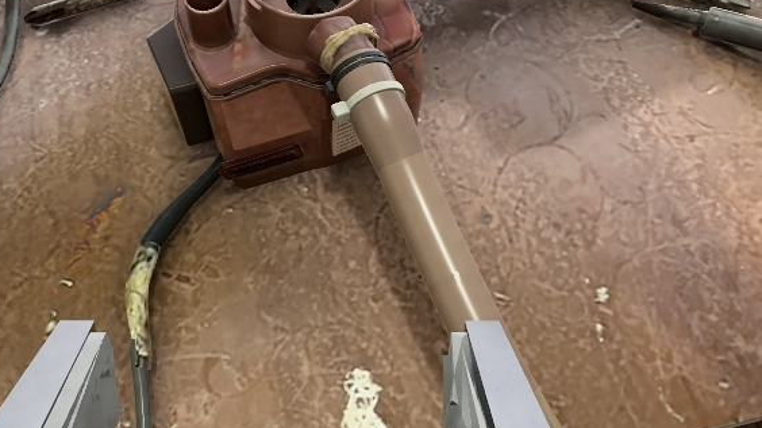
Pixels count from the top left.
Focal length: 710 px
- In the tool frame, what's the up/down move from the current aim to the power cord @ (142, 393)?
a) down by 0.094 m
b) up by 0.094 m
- a
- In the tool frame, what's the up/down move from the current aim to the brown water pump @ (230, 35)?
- up by 0.005 m
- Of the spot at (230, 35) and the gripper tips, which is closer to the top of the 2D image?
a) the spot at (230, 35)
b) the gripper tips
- a
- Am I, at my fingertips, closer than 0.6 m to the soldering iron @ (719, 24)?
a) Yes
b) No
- a
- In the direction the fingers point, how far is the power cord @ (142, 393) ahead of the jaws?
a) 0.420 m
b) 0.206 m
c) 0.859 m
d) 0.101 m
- d
